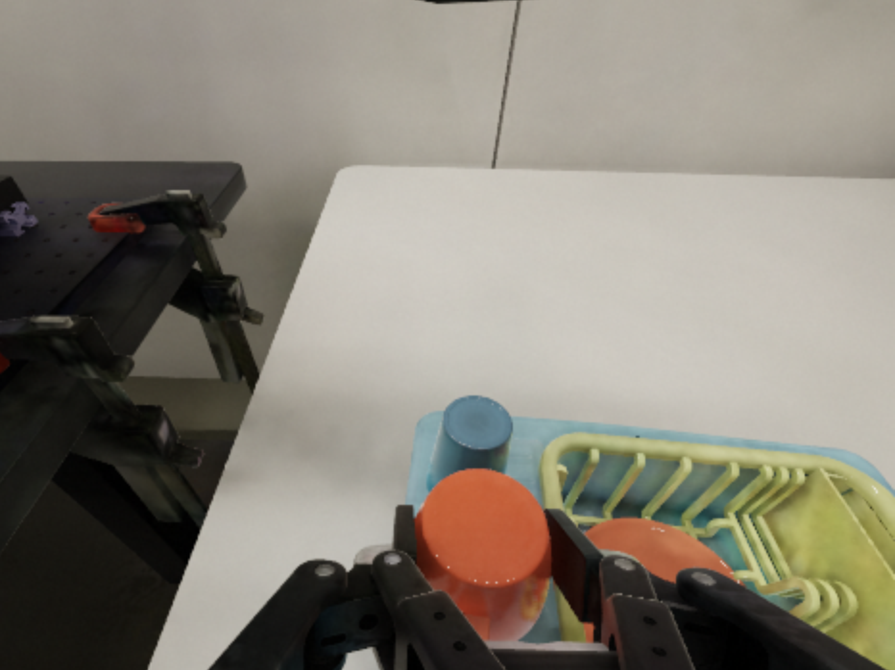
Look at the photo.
To grab the yellow green drying rack at x=809, y=536, do I steer left or right? Right.
Please estimate how far the yellow green drying rack at x=809, y=536 lies ahead of the gripper tips along its pointing axis. Answer in centimeters. Around 5.5 cm.
